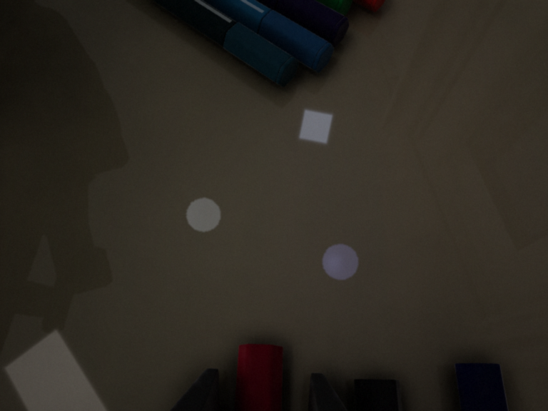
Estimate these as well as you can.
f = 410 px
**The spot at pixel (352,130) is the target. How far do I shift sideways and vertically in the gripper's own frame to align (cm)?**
In the gripper's frame, pointing the fingers straight at the spot at pixel (352,130) calls for a shift of 2.8 centimeters to the right and 5.4 centimeters up.

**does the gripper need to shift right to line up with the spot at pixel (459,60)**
Yes

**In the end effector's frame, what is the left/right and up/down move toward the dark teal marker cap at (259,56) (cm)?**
Shift 0.4 centimeters to the left and 7.8 centimeters up.

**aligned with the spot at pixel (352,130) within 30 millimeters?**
No

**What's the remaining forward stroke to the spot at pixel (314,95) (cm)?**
Still 7.2 centimeters.

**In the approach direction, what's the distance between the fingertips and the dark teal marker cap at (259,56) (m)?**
Still 0.070 meters.

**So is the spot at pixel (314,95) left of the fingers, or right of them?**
Going by the photo, right.

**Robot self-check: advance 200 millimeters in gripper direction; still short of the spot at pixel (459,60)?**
No

